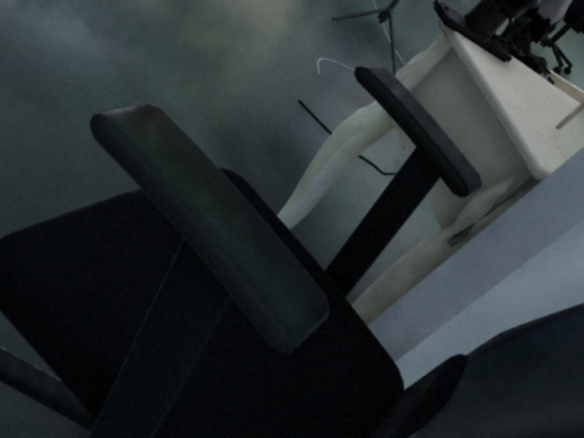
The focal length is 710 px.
Work out whether the black office chair at (100, 282) or point (582, 247) is the more distant one.
Point (582, 247) sits farther back.

Is the camera closer to point (146, 32) than to point (560, 230)? Return a boolean.
false

Tell me: point (46, 167) or point (467, 344), which is nearer the camera?
point (467, 344)

Is point (201, 100) more in the foreground than point (129, 388)? Return a boolean.
false

